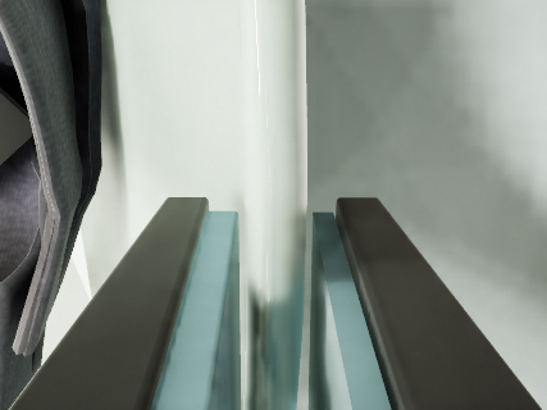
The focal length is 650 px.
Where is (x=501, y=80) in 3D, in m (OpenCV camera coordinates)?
(0.037, -0.020, 0.106)

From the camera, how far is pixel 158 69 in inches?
4.03

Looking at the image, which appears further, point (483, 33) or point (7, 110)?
point (7, 110)

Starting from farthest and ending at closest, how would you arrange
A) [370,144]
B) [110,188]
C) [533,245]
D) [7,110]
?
[110,188], [7,110], [370,144], [533,245]

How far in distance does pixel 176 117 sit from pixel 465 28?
52 mm

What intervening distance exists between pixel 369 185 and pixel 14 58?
74mm

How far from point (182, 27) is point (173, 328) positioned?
0.176ft

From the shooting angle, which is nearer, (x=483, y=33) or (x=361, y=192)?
(x=483, y=33)

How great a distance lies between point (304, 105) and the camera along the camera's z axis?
0.046 meters

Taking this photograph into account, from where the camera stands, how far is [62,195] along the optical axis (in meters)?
0.136

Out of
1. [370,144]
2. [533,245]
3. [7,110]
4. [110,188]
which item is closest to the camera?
[533,245]

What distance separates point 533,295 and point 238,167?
65 millimetres

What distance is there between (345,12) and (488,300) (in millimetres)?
63

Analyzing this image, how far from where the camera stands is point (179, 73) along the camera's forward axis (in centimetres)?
8.8

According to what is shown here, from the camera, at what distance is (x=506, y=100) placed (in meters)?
0.106

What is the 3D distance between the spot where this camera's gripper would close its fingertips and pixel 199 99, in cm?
3.1

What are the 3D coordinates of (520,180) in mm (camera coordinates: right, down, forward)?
(41, -4, 107)

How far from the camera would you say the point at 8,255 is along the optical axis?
0.589ft

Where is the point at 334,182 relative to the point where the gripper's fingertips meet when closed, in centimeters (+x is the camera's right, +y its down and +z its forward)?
(1.4, -1.9, 7.7)

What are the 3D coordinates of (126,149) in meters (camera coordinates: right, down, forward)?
(-0.034, -0.013, 0.148)

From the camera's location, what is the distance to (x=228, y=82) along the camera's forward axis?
0.223 ft

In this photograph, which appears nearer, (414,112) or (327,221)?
(327,221)

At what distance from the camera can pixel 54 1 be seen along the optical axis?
0.146 meters

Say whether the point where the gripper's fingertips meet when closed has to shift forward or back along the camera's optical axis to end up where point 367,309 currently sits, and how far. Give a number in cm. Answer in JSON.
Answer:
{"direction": "back", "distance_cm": 2.4}

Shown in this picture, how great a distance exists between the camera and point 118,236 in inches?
7.32

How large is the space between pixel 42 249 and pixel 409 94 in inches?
3.29

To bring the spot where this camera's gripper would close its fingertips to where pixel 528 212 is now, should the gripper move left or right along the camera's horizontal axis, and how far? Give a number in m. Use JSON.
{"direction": "right", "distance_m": 0.042}
